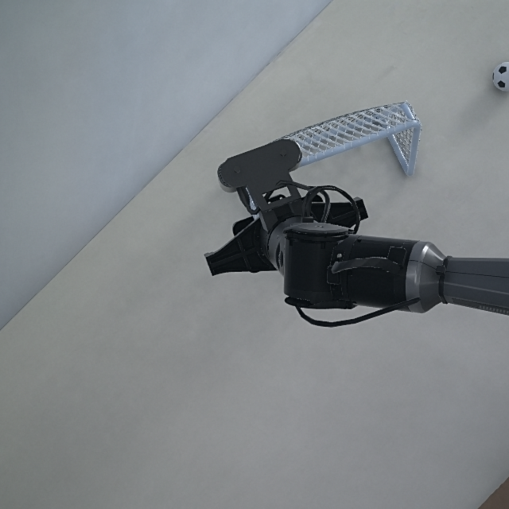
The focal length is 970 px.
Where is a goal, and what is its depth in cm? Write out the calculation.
Location: (389, 130)
Endpoints: (299, 129), (419, 139)
Apparent size = sqrt((419 - 299)**2 + (139 - 129)**2) = 120 px
True size ~ 13.3 cm
Distance from the camera = focal length * true size / apparent size = 970 * 13.3 / 120 = 107.5 cm
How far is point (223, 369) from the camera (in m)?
1.057
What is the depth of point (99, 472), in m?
1.013
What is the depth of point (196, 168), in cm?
115.4
